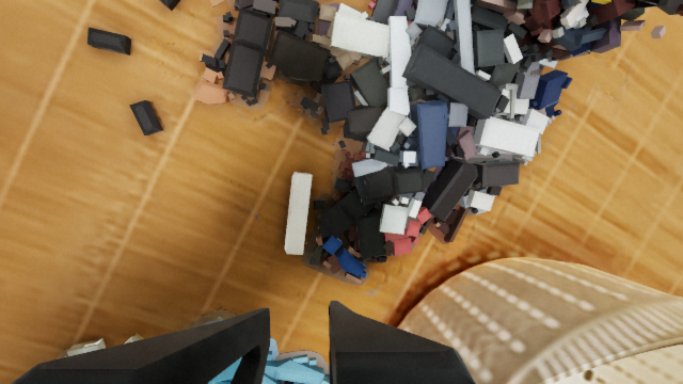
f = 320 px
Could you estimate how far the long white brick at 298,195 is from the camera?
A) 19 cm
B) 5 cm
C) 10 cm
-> A) 19 cm
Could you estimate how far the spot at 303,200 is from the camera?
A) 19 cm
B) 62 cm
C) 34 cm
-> A) 19 cm
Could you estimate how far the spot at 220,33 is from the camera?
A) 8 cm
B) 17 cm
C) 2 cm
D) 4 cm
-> B) 17 cm
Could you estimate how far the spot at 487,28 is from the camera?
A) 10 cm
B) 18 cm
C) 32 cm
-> B) 18 cm
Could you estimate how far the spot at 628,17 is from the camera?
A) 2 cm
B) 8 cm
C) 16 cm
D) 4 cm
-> C) 16 cm
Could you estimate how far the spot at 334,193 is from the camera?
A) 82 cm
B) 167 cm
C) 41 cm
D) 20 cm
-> D) 20 cm
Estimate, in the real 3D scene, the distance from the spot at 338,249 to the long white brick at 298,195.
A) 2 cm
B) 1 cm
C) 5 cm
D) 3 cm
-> C) 5 cm
